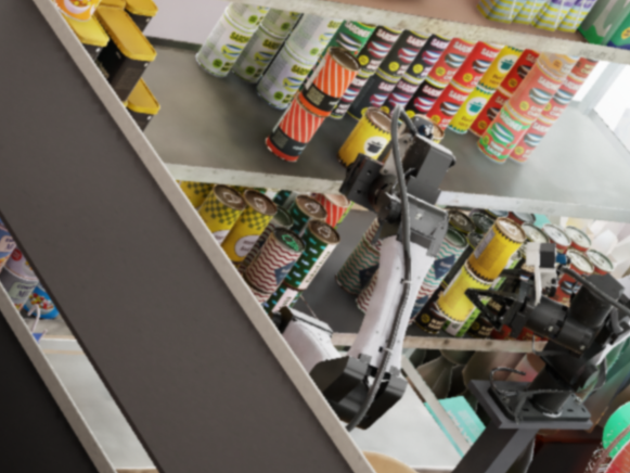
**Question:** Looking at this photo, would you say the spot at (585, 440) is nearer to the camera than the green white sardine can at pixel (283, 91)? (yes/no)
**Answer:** no

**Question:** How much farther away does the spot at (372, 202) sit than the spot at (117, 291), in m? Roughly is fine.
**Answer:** 0.9 m

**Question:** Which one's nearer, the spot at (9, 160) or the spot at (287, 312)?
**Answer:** the spot at (9, 160)

